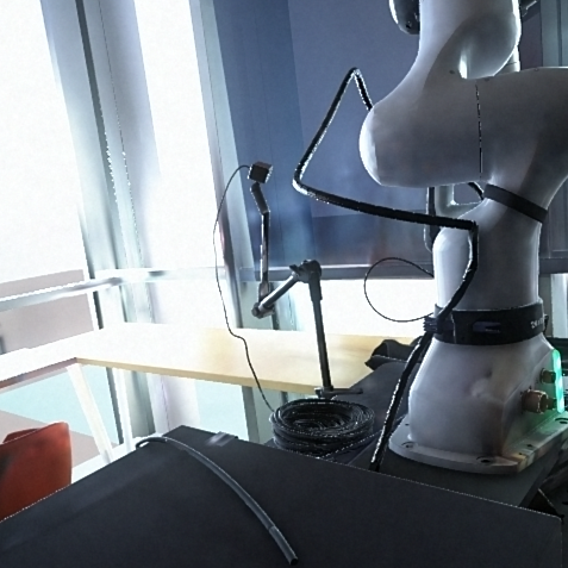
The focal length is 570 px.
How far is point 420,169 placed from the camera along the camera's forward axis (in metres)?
0.632

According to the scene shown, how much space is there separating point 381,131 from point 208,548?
454 millimetres

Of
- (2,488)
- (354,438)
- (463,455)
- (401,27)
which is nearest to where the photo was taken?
(463,455)

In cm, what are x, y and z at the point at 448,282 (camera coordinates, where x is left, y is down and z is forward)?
(-18.4, -0.1, 64.7)

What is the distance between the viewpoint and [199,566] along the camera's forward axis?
0.387 m

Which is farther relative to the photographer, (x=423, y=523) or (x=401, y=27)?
(x=401, y=27)

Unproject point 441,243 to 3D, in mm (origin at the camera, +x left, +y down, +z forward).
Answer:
(-177, -45, 652)

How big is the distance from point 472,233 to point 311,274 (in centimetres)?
39.7

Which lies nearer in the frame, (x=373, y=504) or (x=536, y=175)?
(x=373, y=504)

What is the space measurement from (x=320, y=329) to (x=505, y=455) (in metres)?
0.454

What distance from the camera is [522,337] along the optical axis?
615 mm

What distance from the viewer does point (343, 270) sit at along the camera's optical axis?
72.32 inches

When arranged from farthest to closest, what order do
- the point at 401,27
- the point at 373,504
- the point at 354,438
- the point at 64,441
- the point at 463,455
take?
the point at 64,441 → the point at 401,27 → the point at 354,438 → the point at 463,455 → the point at 373,504

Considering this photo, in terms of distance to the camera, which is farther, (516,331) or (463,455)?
(516,331)

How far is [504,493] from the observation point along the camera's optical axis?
515mm

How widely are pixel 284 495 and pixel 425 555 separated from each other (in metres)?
0.132

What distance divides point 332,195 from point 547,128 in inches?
8.66

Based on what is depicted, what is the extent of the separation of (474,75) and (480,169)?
135mm

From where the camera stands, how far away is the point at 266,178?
3.665 ft

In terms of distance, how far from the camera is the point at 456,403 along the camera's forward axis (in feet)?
1.917

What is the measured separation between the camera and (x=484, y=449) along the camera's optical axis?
0.570 metres

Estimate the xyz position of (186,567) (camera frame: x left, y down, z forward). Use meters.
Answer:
(0.069, 0.199, 0.388)

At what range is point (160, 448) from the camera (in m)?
0.587
